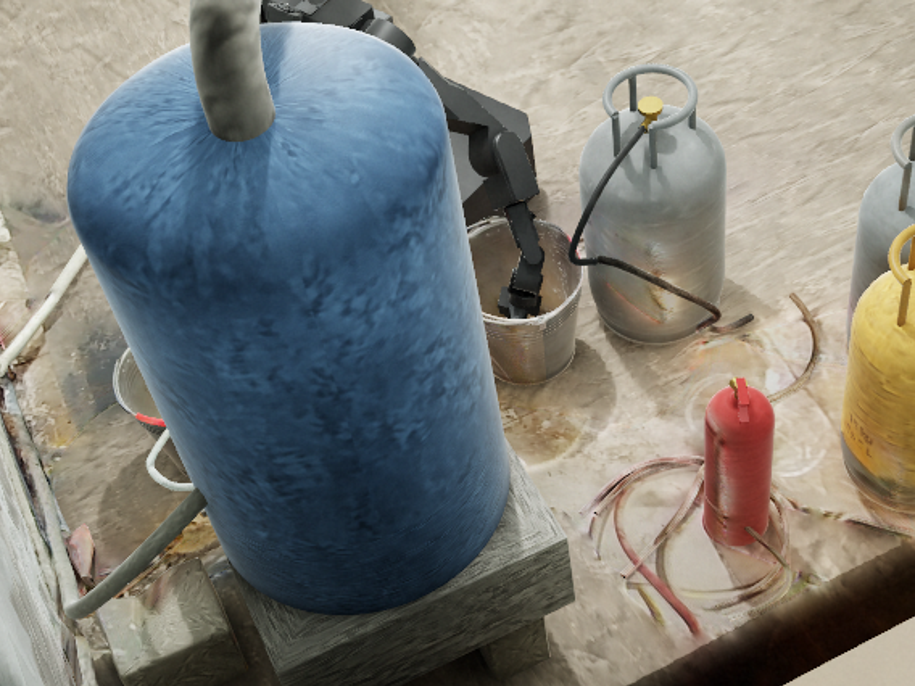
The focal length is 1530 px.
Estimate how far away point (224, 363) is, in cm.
234.8
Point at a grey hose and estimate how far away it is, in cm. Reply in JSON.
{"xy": [65, 577], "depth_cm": 341.1}
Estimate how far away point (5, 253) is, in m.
4.299
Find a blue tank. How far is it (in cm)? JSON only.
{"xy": [258, 369], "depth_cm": 235.1}
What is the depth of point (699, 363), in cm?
376.1
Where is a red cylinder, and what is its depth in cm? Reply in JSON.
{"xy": [730, 500], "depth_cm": 328.1}
